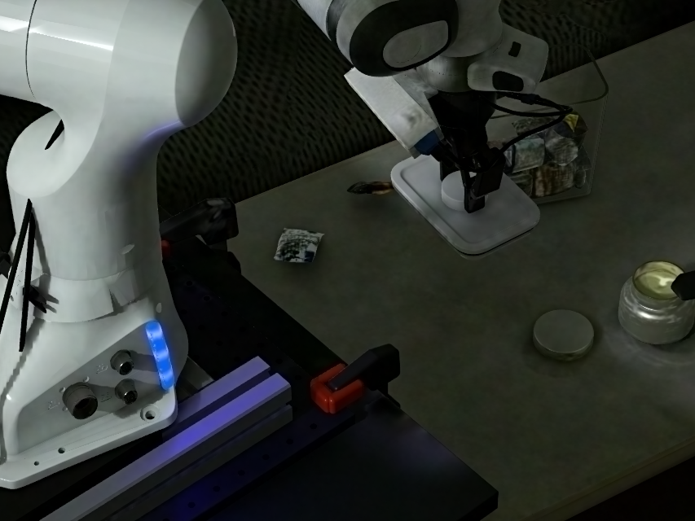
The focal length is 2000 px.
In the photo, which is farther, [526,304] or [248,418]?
[526,304]

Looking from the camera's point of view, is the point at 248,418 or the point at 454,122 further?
the point at 454,122

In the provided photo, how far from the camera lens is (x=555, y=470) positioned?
2006 millimetres

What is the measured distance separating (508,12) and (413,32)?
792mm

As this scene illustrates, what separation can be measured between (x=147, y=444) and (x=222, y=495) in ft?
0.243

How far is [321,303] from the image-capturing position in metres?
2.180

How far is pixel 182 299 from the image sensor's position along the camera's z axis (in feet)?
5.784

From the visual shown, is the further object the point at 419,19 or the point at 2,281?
the point at 419,19

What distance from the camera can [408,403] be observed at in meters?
2.074

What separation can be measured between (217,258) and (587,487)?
1.503 ft

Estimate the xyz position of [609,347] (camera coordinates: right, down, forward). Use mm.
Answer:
(278, 92, 2124)

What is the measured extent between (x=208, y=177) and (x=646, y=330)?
1.918 ft

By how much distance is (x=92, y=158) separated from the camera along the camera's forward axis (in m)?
1.409

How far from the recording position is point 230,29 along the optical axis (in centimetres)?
137.7

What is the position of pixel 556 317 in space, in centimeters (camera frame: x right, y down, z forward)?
(22.4, 6.1, 213.7)

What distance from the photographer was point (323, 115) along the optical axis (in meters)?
2.469

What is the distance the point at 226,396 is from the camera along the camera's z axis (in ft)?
5.322
